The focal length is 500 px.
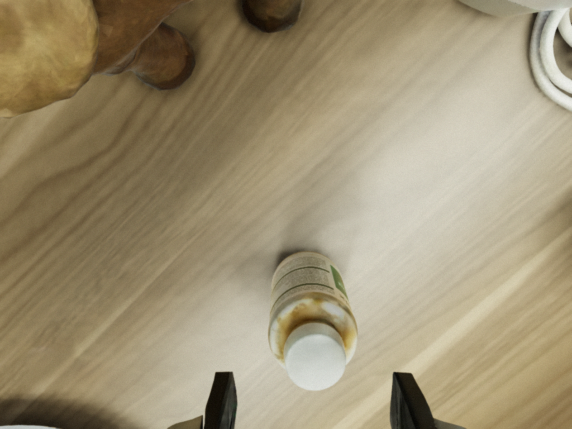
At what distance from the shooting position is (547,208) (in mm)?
296

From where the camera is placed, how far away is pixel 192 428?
15.4 centimetres

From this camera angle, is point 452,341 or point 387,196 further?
point 452,341

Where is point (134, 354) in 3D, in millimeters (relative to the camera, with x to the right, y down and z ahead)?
(-96, 89, 318)

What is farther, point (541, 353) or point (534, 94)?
point (541, 353)

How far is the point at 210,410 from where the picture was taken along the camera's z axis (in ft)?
0.521

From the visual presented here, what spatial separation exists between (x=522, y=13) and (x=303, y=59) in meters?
0.110

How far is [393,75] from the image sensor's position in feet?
0.910

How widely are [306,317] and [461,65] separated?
16.2 cm

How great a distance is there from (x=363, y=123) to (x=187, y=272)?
137 mm

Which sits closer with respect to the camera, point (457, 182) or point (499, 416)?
point (457, 182)

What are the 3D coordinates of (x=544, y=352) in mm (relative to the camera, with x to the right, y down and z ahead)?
(163, 87, 319)

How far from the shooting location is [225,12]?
0.269 meters

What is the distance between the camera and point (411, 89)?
27.9 centimetres

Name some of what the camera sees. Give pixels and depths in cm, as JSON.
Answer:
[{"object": "white rope", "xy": [540, 37], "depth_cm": 26.6}]

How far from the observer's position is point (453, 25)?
0.890ft

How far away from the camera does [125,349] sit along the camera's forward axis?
0.318 metres

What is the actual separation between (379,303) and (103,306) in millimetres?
170
